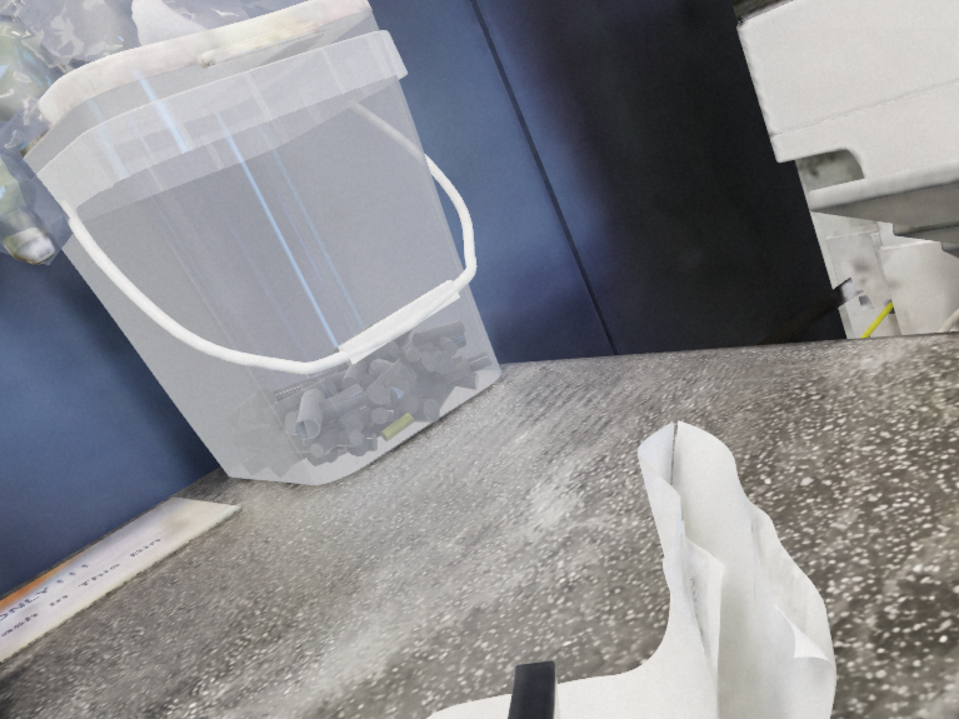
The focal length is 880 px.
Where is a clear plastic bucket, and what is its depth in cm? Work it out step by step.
Location: (325, 276)
Opposite edges: (192, 65), (367, 464)
Apparent size = √((367 - 192)² + (464 - 65)²) = 436 px
Real size ≈ 23.2 cm
Distance from the camera = focal length × real size / apparent size = 880 × 23.2 / 436 = 46.8 cm
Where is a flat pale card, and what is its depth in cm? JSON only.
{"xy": [194, 519], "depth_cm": 57.8}
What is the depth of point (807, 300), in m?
1.198
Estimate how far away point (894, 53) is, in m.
0.671
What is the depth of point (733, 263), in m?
1.096
